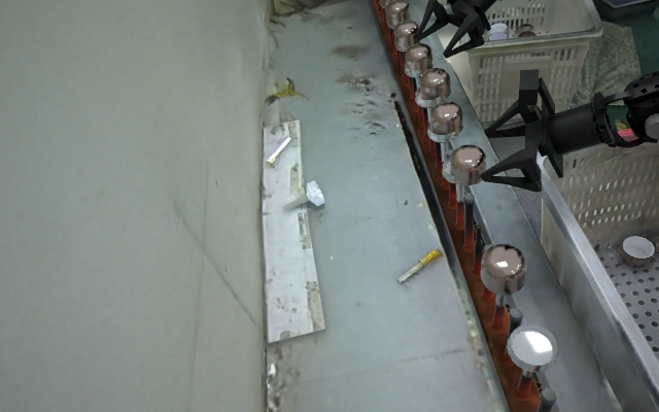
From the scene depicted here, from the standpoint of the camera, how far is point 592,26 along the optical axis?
1080mm

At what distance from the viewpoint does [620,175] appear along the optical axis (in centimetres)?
84.2

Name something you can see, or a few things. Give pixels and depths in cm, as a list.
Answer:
- shiny copper cap (423, 56): 92.5 cm
- white strip (287, 315): 85.4 cm

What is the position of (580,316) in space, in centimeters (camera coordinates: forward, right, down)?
(79.9, 41.8, 18.5)

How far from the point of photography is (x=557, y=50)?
1119mm

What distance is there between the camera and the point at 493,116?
1.305m

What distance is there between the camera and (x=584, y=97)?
2.099m

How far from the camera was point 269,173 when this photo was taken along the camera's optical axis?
1115 millimetres

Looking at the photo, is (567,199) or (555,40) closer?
(567,199)

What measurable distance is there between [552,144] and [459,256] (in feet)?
0.868

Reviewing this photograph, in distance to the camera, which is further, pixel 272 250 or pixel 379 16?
pixel 379 16

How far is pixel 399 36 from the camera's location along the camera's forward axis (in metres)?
1.005

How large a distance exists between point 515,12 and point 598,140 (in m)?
1.022

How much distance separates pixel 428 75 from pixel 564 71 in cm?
49.6

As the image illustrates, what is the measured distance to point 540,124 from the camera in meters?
0.643

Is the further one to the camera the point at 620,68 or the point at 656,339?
the point at 620,68

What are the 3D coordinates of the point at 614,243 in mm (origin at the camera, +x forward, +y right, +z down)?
(981, 583, 77)

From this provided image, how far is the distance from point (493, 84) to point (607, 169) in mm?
468
